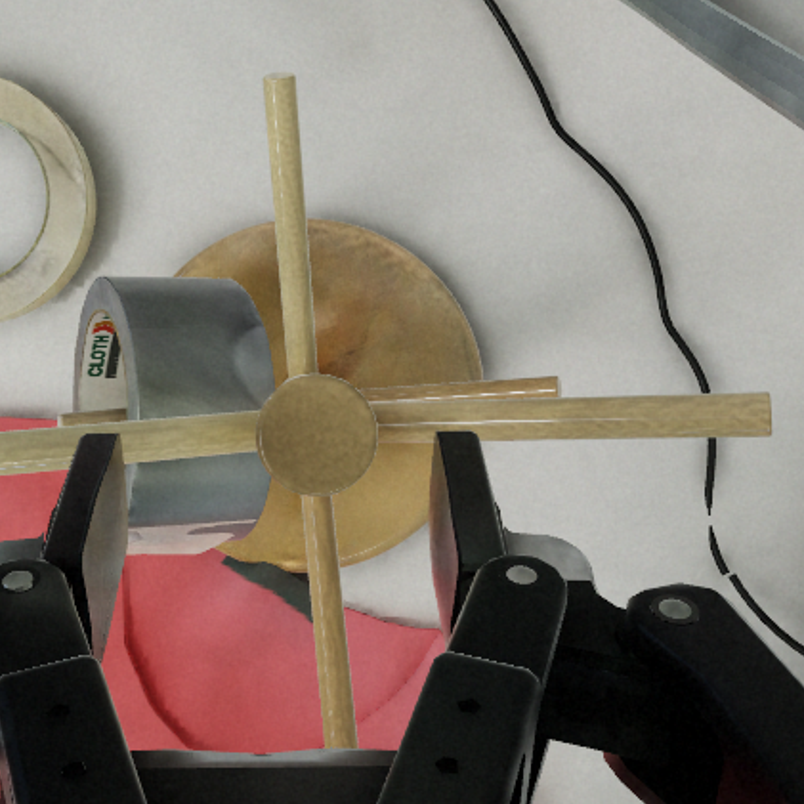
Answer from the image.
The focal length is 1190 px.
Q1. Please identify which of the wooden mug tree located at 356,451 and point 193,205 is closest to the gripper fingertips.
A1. Closer one's the wooden mug tree.

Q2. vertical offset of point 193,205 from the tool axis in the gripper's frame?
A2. It's 3.3 inches down.

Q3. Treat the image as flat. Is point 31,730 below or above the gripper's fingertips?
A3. In the image, point 31,730 is below the gripper's fingertips.

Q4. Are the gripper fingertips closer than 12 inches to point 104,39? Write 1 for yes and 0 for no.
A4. 0

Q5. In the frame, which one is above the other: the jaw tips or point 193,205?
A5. Point 193,205 appears above the jaw tips in the frame.

